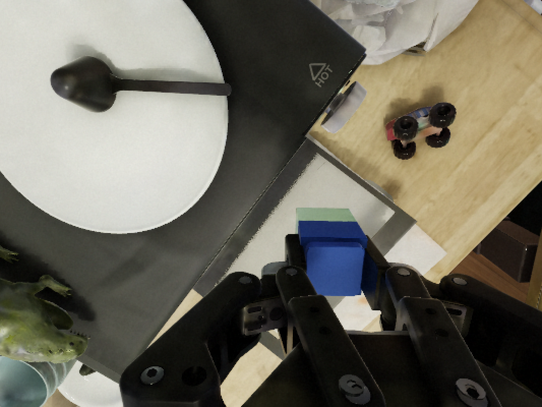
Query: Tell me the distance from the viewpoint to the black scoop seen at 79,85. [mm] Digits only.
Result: 182
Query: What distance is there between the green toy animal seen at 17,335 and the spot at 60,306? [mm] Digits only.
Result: 53
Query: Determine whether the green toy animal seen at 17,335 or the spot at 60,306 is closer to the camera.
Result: green toy animal seen at 17,335
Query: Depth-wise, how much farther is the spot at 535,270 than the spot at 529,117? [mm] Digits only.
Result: 141
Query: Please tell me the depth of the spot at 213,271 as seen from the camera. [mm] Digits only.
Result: 454
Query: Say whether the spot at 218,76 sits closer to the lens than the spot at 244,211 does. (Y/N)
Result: Y.
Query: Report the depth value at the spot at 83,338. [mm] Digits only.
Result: 254
